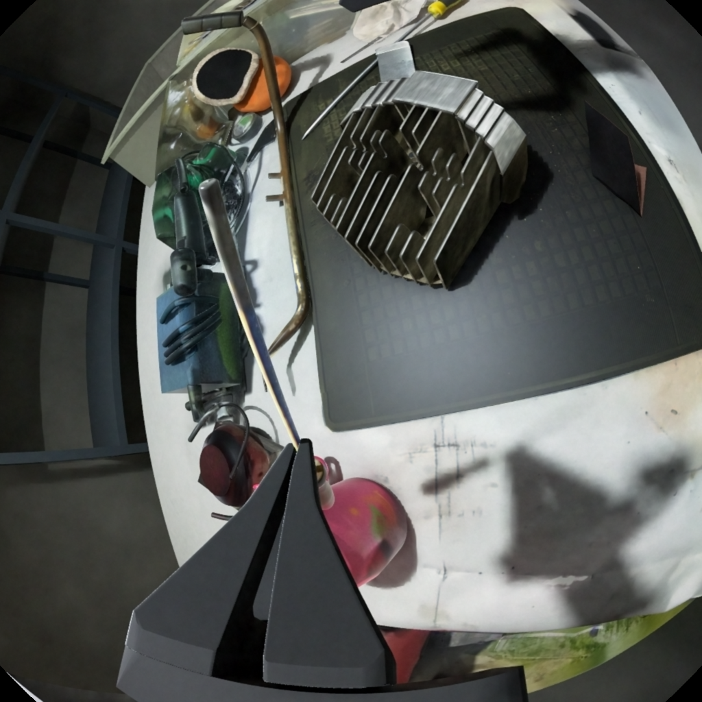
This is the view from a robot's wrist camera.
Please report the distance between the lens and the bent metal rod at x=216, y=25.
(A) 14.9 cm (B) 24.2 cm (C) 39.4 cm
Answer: B
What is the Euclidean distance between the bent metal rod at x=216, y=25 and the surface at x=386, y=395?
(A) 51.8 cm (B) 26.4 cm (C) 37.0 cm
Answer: A
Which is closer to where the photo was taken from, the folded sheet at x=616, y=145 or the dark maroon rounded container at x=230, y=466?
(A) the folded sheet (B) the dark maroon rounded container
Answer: A
